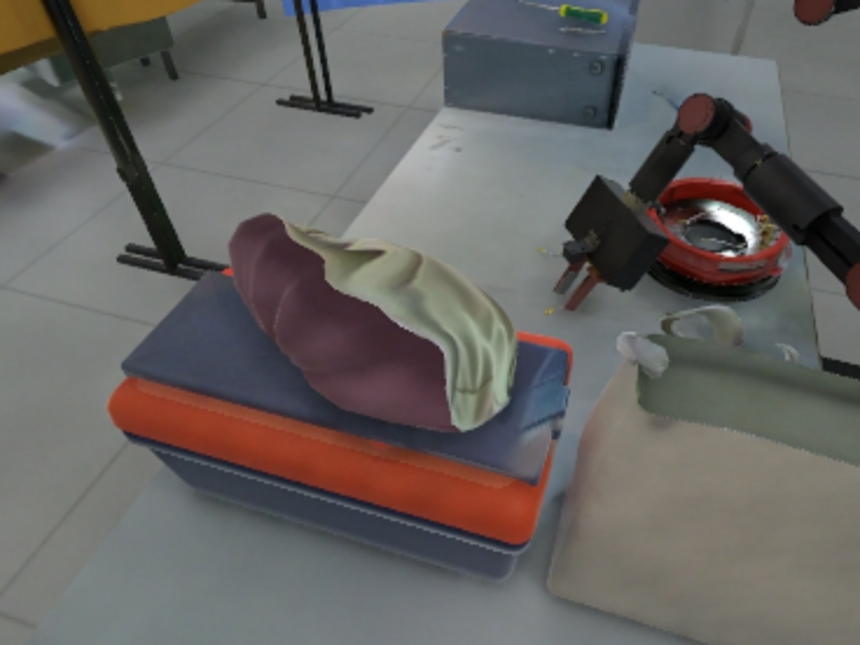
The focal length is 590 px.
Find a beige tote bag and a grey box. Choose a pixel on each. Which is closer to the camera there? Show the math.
Beige tote bag: pixel (819, 517), depth ≈ 43.8 cm
Grey box: pixel (510, 66), depth ≈ 120.8 cm
Comparison: 43.8 < 120.8
Closer: beige tote bag
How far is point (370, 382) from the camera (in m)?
0.440
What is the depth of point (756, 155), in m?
0.679
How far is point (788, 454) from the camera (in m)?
0.423
